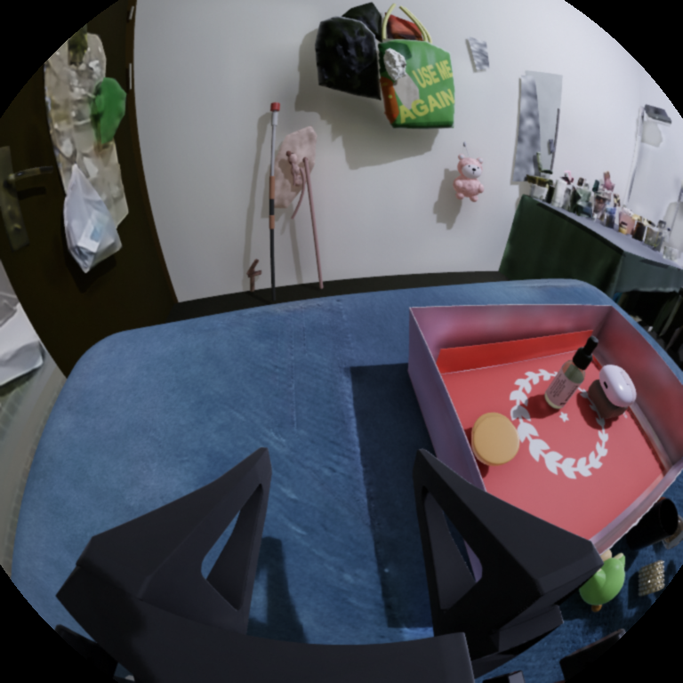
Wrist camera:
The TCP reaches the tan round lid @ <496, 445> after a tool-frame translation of 11.3 cm right, 5.2 cm down and 5.7 cm forward.
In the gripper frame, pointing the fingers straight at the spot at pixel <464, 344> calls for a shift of 12.3 cm right and 1.5 cm down.
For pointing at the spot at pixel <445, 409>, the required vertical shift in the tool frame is down.
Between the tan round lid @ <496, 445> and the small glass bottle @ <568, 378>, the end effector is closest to the tan round lid.
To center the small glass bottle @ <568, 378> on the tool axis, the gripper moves 21.0 cm right and 2.1 cm down.
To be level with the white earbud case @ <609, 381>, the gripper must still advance 9.1 cm.
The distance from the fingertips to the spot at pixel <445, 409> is 10.4 cm.
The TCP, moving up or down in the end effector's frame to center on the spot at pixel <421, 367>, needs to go 1.9 cm down.
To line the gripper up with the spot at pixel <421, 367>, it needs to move 6.5 cm right.
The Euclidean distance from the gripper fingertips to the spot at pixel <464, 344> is 20.9 cm.
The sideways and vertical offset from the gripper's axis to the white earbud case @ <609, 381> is 27.9 cm right and 2.7 cm down.
